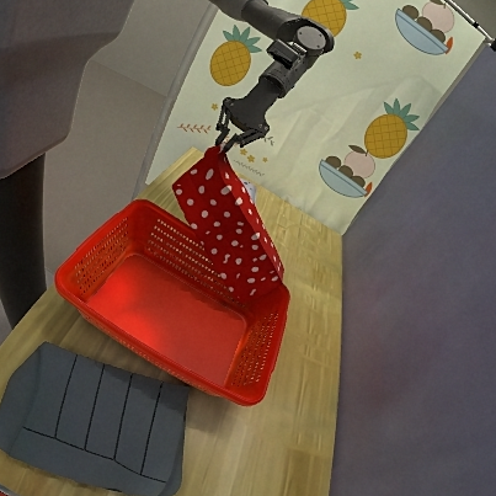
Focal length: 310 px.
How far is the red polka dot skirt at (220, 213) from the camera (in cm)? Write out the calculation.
True size ≈ 26.9 cm
Edges: (196, 162), (260, 296)
Apparent size = √((260 − 196)² + (296 − 162)²) = 148 px
Distance = focal length × true size ÷ apparent size = 310 × 26.9 ÷ 148 = 56.3 cm
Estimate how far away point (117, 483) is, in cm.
26.2
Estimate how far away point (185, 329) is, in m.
0.518
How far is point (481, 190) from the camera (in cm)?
49.9
